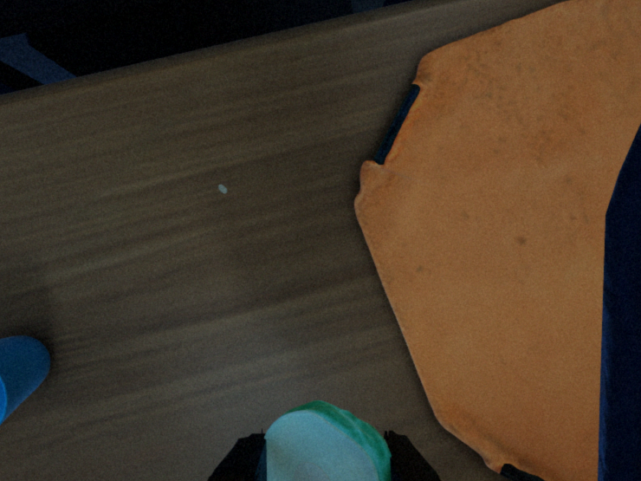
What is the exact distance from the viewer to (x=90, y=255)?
0.844ft

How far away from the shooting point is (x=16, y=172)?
0.825 ft

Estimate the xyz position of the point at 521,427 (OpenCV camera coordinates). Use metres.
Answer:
(0.123, 0.114, 0.281)

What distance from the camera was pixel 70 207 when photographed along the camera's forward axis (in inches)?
10.03

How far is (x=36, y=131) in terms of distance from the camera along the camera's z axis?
0.824 ft

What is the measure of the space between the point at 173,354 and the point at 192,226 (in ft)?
0.244

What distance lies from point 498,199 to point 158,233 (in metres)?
0.198

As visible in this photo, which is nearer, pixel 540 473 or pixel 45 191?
pixel 45 191

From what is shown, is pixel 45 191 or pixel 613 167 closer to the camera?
pixel 45 191

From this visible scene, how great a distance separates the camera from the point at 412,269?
270 mm

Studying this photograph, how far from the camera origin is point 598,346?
28.3cm

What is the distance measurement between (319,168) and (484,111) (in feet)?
0.336

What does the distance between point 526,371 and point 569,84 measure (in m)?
0.173

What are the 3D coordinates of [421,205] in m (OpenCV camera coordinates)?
(0.059, -0.020, 0.269)

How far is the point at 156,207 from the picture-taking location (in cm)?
25.9

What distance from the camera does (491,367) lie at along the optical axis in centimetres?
27.8

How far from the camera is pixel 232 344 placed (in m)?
0.267

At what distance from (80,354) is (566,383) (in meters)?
0.289

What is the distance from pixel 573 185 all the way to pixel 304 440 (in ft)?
0.717

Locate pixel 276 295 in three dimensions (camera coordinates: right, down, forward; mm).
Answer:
(-26, 32, 267)
